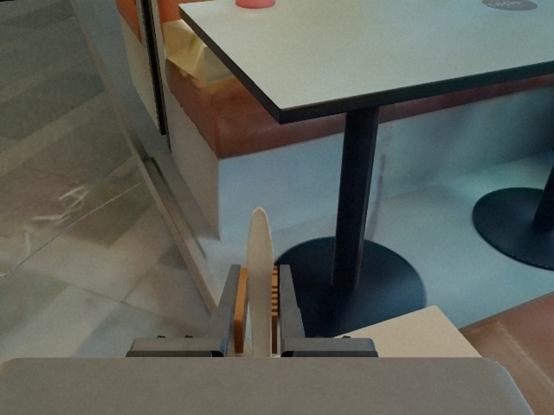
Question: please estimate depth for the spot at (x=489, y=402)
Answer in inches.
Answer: 4.8

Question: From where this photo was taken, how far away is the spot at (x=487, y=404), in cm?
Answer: 12.1

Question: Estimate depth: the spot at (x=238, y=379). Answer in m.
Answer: 0.129

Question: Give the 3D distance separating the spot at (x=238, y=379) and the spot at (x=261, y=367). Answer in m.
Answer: 0.007

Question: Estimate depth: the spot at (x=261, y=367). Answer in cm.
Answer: 13.3

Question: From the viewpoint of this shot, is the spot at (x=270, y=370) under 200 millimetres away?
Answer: Yes

